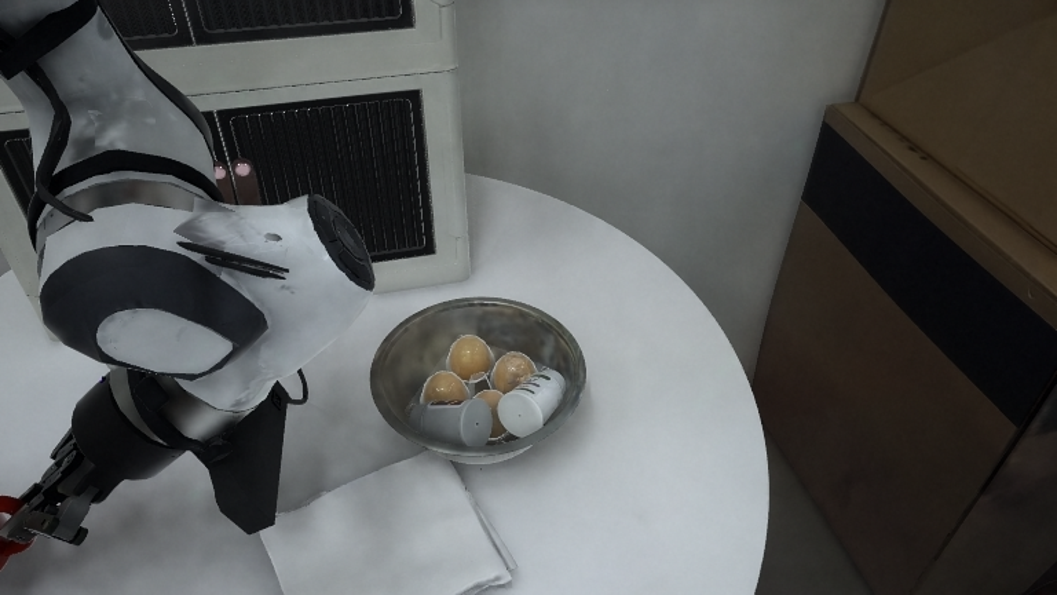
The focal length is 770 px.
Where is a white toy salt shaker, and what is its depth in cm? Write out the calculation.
Location: (520, 408)
Opposite edges: (503, 425), (564, 380)
Apparent span = sqrt((564 - 503)^2 + (425 - 380)^2) = 76 px
Actual span ≈ 7.3 cm
Depth = focal length * actual span / apparent span = 770 * 7.3 / 76 = 74.0 cm
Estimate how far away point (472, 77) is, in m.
1.105
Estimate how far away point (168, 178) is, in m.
0.416
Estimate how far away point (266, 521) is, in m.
0.536
